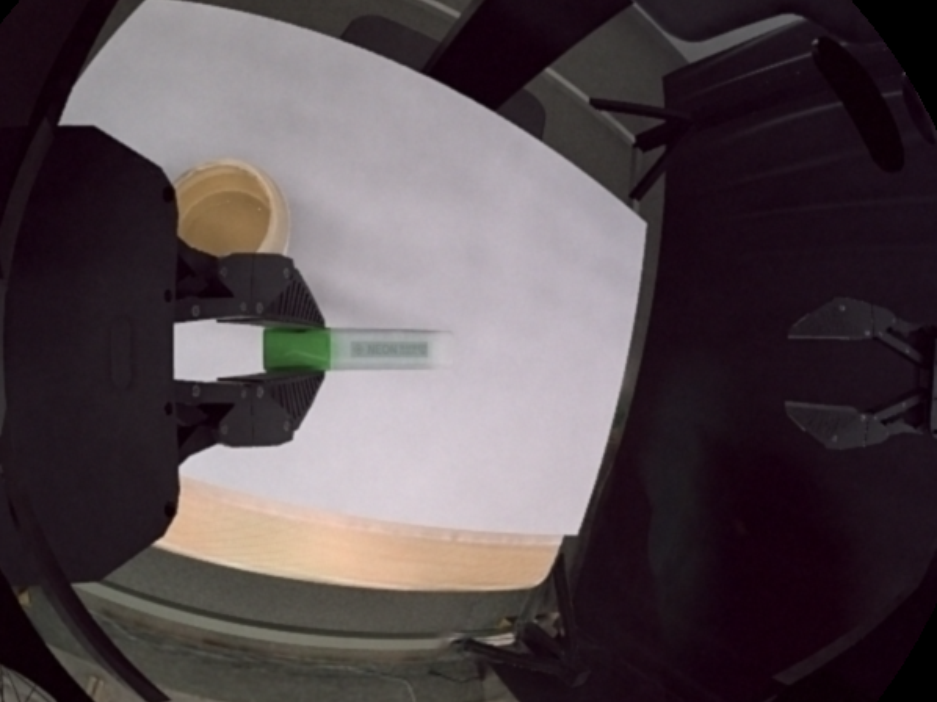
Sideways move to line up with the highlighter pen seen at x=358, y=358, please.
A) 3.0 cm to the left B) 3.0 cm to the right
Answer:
B
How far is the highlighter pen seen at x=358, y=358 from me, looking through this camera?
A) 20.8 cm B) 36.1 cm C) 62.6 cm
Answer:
A
